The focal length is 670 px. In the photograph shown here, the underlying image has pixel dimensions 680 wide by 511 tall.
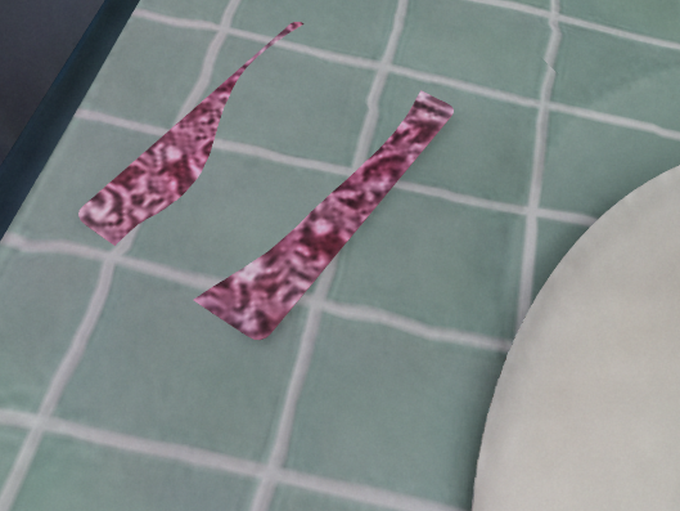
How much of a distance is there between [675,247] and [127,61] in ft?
0.492

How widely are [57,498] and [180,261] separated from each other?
0.179ft

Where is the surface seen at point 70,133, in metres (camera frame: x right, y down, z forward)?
(-0.068, -0.031, 0.174)

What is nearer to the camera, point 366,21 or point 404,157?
point 404,157

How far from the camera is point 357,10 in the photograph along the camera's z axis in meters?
0.202

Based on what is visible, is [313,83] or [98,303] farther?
[313,83]

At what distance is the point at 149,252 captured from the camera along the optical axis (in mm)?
159

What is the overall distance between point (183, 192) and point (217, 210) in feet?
0.033

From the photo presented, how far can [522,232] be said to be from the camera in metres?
0.166

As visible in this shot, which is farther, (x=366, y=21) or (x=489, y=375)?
(x=366, y=21)

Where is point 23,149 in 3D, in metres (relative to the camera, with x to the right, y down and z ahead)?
(-0.080, -0.027, 0.175)

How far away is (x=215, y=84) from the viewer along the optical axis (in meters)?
0.184

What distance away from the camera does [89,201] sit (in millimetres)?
164

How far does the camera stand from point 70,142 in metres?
0.173

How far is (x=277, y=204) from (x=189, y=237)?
0.073ft

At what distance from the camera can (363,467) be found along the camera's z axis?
137 millimetres

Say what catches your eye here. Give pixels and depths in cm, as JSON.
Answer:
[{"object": "pink patterned strip", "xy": [283, 274], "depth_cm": 15.7}]

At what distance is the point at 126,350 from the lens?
14.7 centimetres
